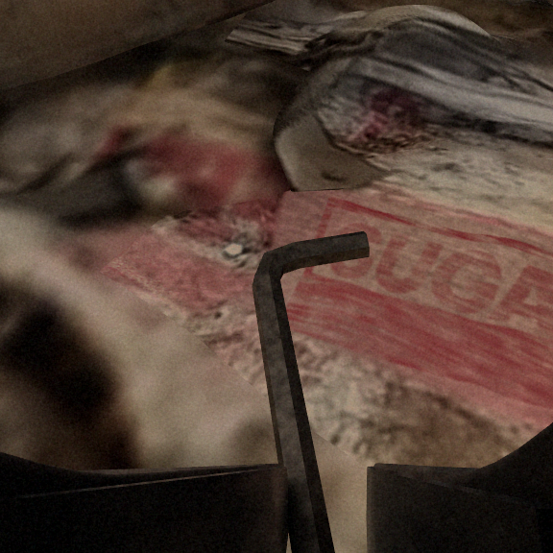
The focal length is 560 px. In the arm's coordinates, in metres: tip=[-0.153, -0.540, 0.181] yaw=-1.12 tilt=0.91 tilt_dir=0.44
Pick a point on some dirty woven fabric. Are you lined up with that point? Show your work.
Dirty woven fabric: pixel (394, 57)
Going straight down, the gripper lands at: (333, 529)
Error right in the image ≈ 0.032 m
Error up in the image ≈ 0.258 m
Image right, in the arm's axes = (cos(yaw), sin(yaw)) = (cos(-1.12), sin(-1.12)) = (0.436, -0.900)
Image up, in the arm's axes = (-sin(yaw), cos(yaw)) = (0.900, 0.436)
Move = error right * image right + error up * image up = 0.032 * (0.436, -0.900) + 0.258 * (0.900, 0.436) = (0.246, 0.084) m
Target = tip + move = (-0.153, -0.540) + (0.246, 0.084) = (0.093, -0.456) m
Length of the move = sqrt(0.246^2 + 0.084^2) = 0.260 m
Lined up (within 0.02 m)? 0.260 >= 0.02, so no
